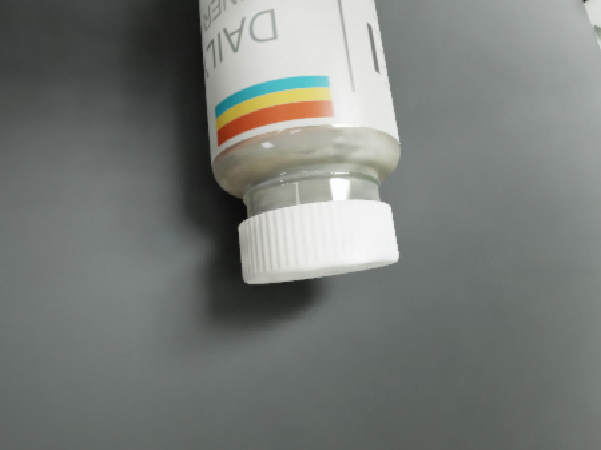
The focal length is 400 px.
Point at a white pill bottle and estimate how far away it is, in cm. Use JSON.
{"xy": [318, 66], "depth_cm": 8.8}
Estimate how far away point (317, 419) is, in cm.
11.7
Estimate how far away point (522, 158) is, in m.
0.226
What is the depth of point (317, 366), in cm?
12.2
